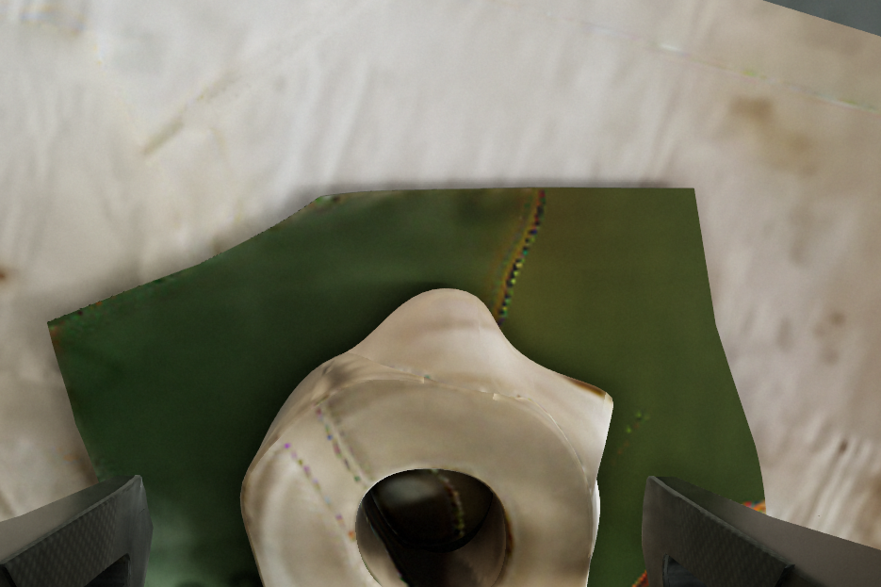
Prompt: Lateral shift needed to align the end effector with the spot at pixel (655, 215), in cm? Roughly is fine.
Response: That's 4 cm to the right.

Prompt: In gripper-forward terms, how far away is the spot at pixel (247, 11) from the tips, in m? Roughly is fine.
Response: 0.02 m or so.

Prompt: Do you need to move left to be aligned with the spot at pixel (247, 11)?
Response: yep

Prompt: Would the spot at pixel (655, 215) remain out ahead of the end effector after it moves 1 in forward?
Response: nope

